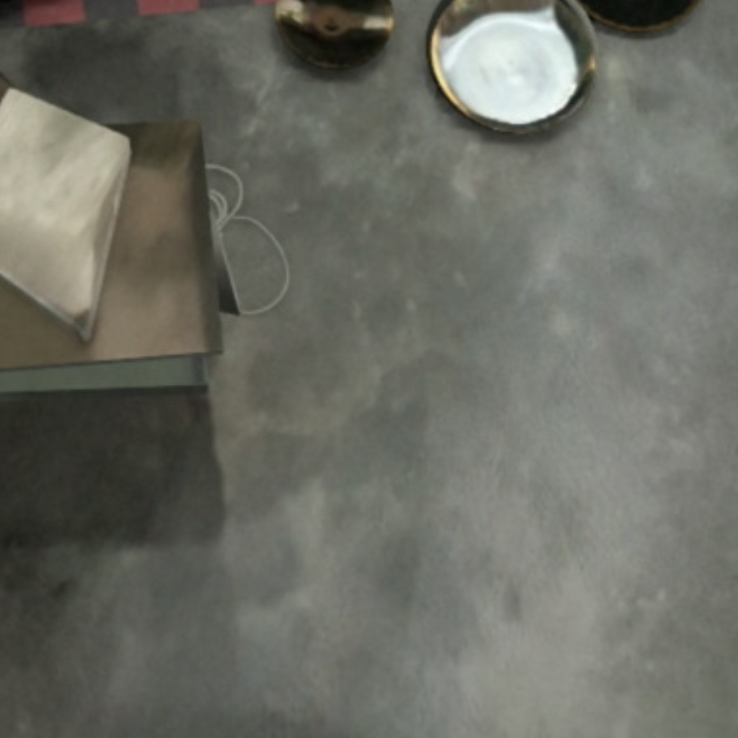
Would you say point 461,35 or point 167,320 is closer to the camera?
point 167,320

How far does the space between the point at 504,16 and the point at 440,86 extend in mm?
216

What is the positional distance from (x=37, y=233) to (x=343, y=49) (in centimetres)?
74.5

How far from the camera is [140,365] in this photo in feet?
5.87

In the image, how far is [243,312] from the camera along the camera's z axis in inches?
81.75

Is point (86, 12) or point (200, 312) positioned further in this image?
point (86, 12)

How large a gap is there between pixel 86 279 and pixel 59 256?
5.2 cm

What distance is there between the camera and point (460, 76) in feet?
7.23

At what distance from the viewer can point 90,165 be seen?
172.5cm

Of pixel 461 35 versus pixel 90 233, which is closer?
pixel 90 233

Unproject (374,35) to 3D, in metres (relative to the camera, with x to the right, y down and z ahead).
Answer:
(0.010, -0.609, 2.170)

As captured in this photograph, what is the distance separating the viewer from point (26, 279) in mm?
1679

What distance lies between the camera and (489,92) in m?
2.20

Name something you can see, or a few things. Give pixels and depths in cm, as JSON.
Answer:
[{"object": "small plate", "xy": [357, 16], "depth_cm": 218.6}, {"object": "shiny plate", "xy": [531, 74], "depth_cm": 222.5}, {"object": "off-white slab", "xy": [53, 210], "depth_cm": 170.4}]

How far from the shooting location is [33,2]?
2146 mm

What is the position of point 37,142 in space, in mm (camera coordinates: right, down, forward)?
(-486, -333, 1722)

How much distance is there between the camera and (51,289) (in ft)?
5.51
